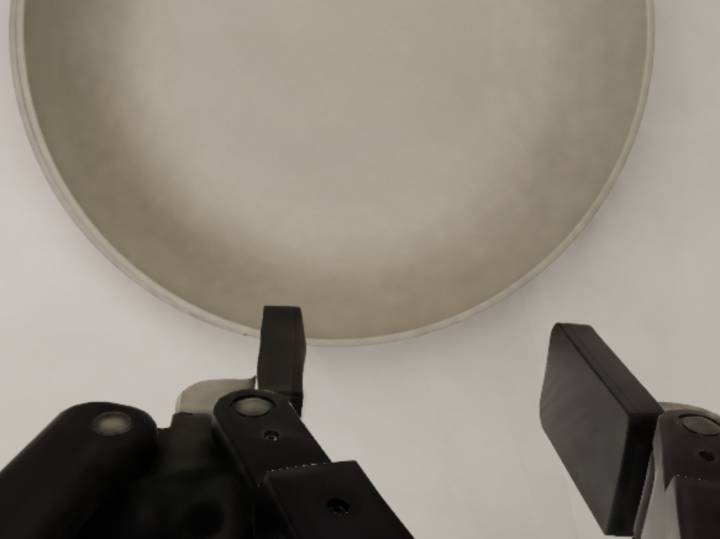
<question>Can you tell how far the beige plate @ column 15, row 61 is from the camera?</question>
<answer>28.6 cm</answer>
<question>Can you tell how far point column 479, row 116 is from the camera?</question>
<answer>33.6 cm</answer>
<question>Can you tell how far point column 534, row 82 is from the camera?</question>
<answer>33.5 cm</answer>
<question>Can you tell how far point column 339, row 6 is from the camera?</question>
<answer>33.1 cm</answer>
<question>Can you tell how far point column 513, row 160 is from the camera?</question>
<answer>33.5 cm</answer>
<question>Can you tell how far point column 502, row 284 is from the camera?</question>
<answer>30.4 cm</answer>
